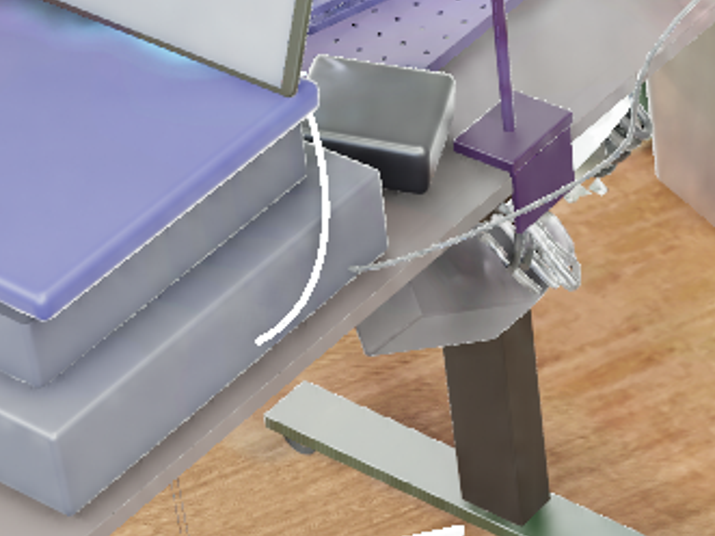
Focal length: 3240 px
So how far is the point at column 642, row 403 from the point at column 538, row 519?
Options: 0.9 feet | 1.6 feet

0.9 feet

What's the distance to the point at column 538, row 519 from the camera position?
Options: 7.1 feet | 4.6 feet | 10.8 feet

10.8 feet

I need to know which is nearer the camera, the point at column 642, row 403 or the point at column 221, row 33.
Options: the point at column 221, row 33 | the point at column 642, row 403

the point at column 221, row 33

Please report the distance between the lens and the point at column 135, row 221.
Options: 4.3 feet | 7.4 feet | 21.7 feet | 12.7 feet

7.4 feet

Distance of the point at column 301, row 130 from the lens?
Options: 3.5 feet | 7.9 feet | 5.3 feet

7.9 feet

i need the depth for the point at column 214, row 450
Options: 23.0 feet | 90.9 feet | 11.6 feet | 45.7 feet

11.6 feet

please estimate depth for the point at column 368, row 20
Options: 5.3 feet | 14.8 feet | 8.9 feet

8.9 feet

